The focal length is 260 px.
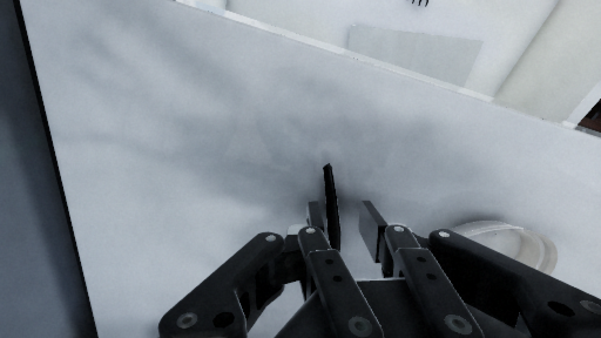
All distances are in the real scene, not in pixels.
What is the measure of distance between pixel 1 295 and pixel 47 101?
4.70 inches

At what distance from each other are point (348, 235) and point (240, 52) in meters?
0.137

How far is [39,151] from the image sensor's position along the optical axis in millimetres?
154

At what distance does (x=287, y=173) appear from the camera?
0.159 metres

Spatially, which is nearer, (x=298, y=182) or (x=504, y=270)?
(x=504, y=270)

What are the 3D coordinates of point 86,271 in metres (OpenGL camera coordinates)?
(-0.171, -0.082, -0.207)

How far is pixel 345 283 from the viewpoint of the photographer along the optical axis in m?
0.081

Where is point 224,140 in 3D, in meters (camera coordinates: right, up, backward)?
(-0.043, 0.016, -0.147)

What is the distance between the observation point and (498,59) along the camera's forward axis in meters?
0.267

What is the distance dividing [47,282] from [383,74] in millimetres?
266

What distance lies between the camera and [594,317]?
73 mm

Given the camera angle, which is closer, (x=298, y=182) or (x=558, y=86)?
(x=298, y=182)

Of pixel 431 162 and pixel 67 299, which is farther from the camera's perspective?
pixel 67 299

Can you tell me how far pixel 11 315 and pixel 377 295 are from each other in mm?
227

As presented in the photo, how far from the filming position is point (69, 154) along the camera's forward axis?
151 mm

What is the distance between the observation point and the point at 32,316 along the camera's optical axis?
0.181 metres

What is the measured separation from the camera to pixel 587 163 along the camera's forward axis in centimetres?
15.7

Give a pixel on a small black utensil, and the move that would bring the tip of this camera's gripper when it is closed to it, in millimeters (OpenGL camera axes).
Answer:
[328, 170], offset (-8, 29, 21)
